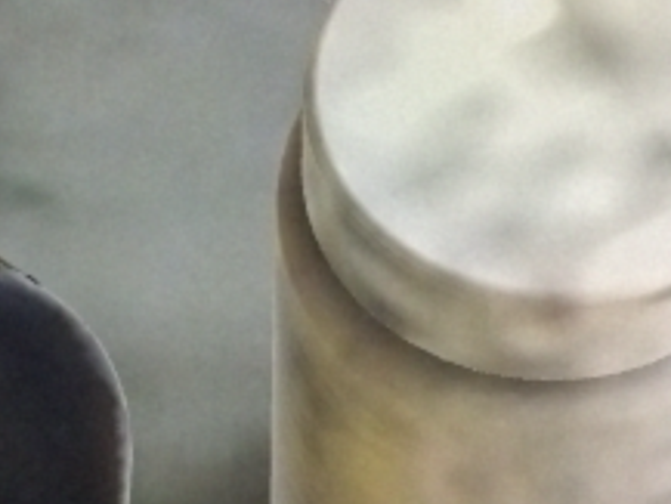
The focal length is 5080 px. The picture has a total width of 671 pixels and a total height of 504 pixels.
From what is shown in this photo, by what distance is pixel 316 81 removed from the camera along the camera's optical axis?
1.523 feet

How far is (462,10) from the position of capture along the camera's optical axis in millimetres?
468

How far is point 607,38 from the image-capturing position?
0.467m

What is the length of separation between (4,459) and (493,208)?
5.3cm

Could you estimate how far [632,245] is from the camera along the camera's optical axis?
1.493 feet

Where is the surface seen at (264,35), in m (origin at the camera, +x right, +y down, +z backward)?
(-0.008, -0.025, -0.580)

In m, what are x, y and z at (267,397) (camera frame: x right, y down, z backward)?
(-0.007, 0.016, -0.555)

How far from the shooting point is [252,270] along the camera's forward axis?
1.848 ft

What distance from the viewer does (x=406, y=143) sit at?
0.461 metres

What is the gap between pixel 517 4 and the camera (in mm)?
469

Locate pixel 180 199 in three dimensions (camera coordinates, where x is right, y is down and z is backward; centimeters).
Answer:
(-1.7, -0.6, -56.8)

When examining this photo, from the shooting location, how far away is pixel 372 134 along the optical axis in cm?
46.1

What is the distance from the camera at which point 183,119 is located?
57.4cm
